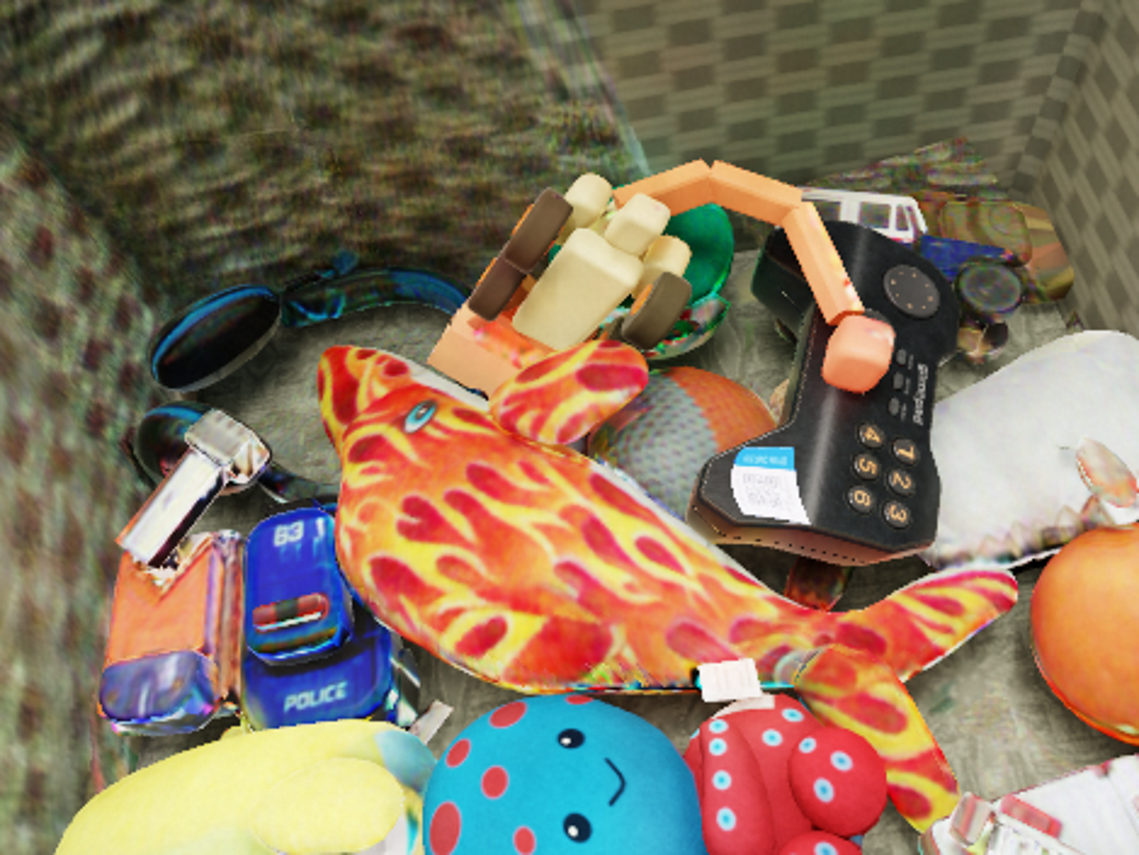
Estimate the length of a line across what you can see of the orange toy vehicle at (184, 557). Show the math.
True span ≈ 12.0 cm
Edges: (165, 735), (200, 418)
Span in the image = √((200 − 165)² + (735 − 418)²) = 319 px
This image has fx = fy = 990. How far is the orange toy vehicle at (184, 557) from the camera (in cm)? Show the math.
Distance from the camera = focal length × true span / span in the image = 990 × 12.0 / 319 = 37.2 cm
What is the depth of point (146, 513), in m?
0.39
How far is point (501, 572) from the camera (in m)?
0.34
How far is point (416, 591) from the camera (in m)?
0.34
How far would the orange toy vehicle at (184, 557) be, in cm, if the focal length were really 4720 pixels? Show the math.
Distance from the camera = focal length × true span / span in the image = 4720 × 12.0 / 319 = 177.6 cm
